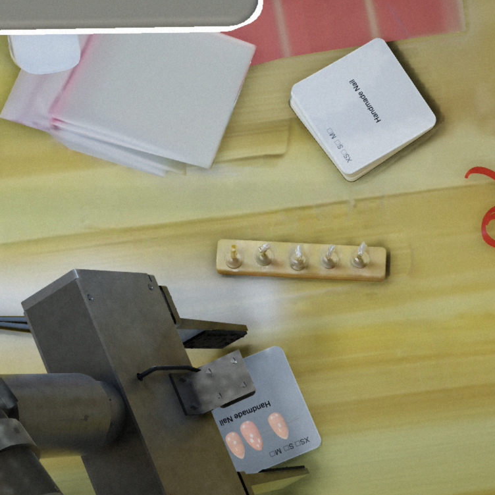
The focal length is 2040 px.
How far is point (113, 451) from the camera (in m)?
1.159
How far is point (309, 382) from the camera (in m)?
1.348
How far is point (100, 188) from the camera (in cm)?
138.1
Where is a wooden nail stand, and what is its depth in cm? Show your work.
Position in the image: (249, 252)
Edge pixels: (216, 256), (385, 264)
Apparent span = √((385 − 216)² + (264 − 256)²) = 169 px
Actual span ≈ 11.3 cm
Depth = focal length × actual span ÷ apparent span = 2040 × 11.3 ÷ 169 = 136.4 cm
